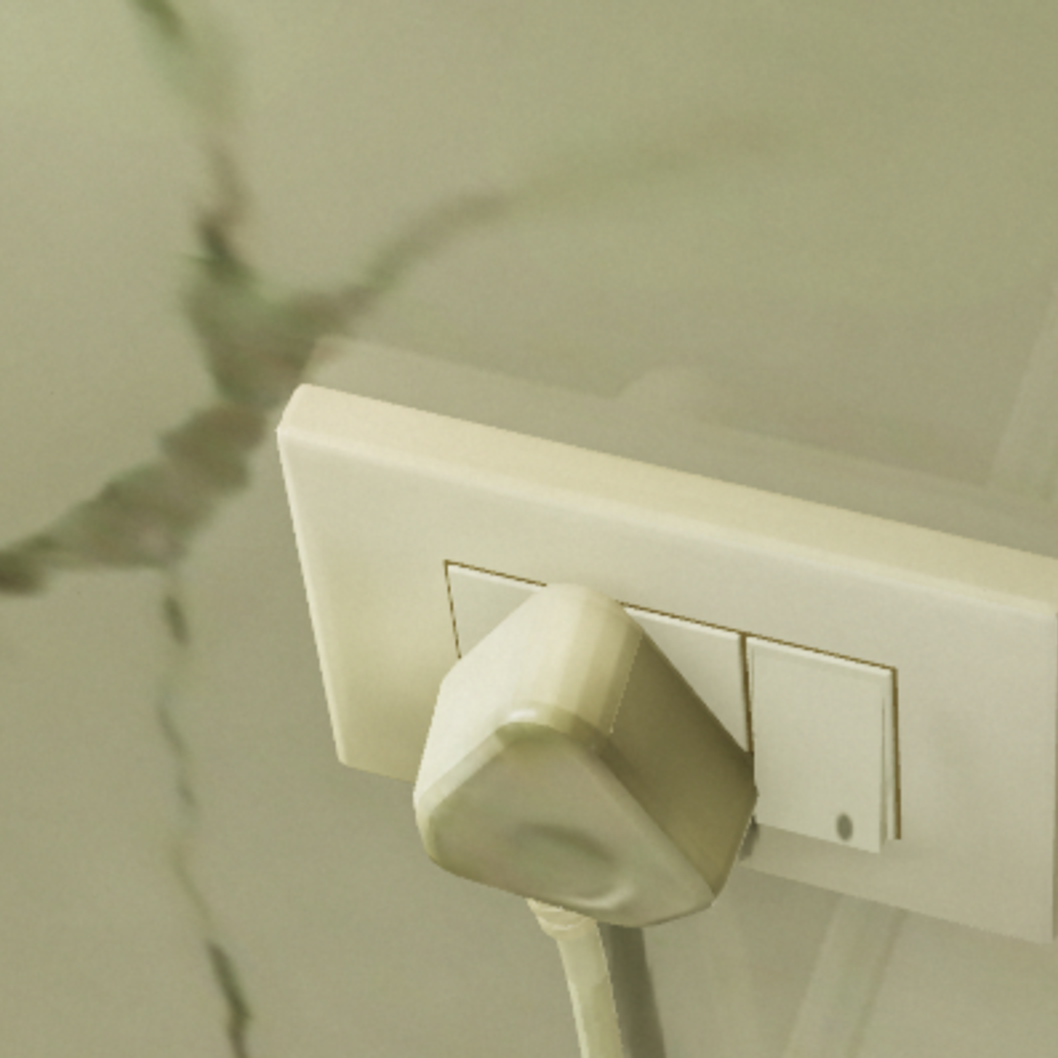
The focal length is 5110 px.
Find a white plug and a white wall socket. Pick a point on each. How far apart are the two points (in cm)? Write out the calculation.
White plug: at (555, 779), depth ≈ 73.6 cm
White wall socket: at (878, 779), depth ≈ 74.4 cm
Offset in the image plane ≈ 4.7 cm
Depth offset = 74.4 - 73.6 = 0.8 cm
Distance = √(offset in the image plane² + depth offset²) = √(4.7² + 0.8²) = 4.8 cm
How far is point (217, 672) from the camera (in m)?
0.817
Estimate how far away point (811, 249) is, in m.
0.668
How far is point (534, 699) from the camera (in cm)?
72.8
